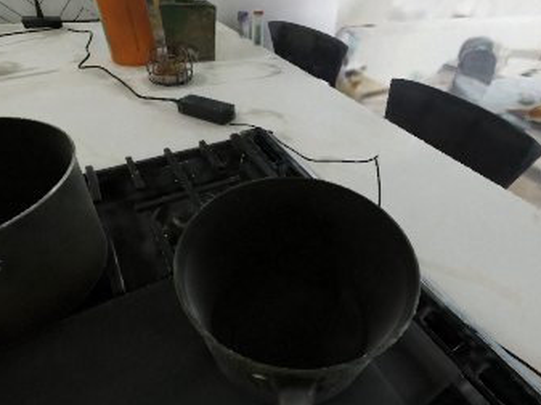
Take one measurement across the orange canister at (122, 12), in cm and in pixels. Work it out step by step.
Physical size ≈ 12.3 cm
Endpoints: (99, 17), (147, 8)
Apparent size = √((147 - 99)² + (17 - 8)²) = 49 px
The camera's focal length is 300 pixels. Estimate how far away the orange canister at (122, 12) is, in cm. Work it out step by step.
Distance = focal length · physical size / apparent size = 300 · 12.3 / 49 = 75.3 cm
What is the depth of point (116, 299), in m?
0.30
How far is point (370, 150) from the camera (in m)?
0.61
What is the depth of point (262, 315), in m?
0.29
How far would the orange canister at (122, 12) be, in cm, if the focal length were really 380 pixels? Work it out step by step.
Distance = focal length · physical size / apparent size = 380 · 12.3 / 49 = 95.4 cm
